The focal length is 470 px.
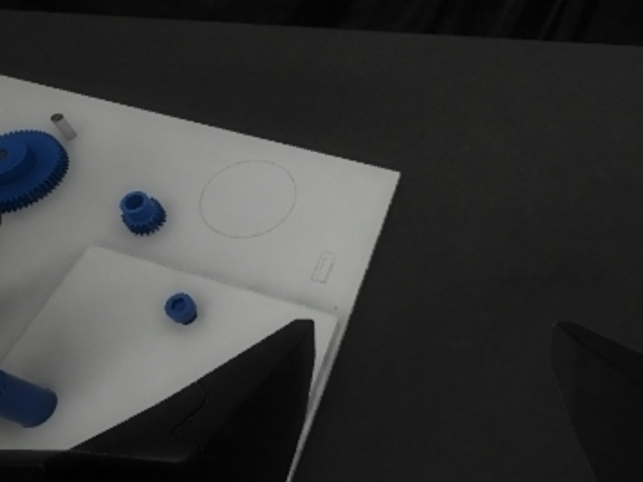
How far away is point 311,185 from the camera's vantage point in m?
0.32

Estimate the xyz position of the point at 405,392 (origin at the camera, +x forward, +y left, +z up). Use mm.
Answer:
(252, -46, -78)

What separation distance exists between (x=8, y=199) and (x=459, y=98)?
312 millimetres

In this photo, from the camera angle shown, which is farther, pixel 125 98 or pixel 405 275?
pixel 125 98

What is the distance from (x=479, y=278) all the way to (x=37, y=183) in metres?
0.28

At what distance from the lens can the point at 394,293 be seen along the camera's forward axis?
280mm

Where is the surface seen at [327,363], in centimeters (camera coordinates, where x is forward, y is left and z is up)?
(25.7, -0.6, -6.3)

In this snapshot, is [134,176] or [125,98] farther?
[125,98]

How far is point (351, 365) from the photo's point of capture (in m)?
0.26

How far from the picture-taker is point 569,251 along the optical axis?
279 millimetres

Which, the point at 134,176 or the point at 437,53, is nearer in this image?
the point at 134,176

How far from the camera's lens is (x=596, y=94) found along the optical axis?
342 millimetres

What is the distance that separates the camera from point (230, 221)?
30.9 centimetres

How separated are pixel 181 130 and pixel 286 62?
107 millimetres

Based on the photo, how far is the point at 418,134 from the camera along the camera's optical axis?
1.114ft

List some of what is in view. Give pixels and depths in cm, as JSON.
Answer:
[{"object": "small blue gear", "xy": [141, 212], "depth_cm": 29.6}, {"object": "large blue gear", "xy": [37, 170], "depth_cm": 33.2}]

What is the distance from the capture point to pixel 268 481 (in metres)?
0.08

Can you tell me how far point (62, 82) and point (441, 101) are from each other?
30.2 centimetres
